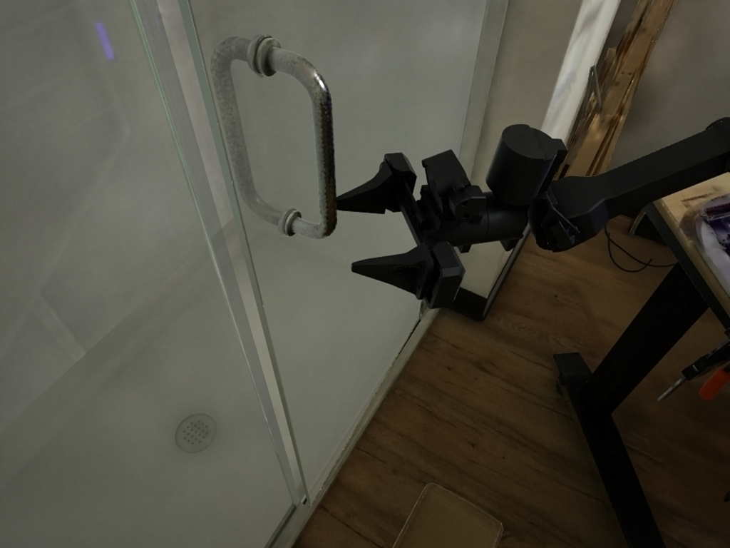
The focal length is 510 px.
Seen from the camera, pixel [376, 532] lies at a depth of 1.3 m.
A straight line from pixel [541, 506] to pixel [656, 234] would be 1.1 m long.
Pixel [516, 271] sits 1.8 m from the camera.
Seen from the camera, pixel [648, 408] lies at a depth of 1.5 m.
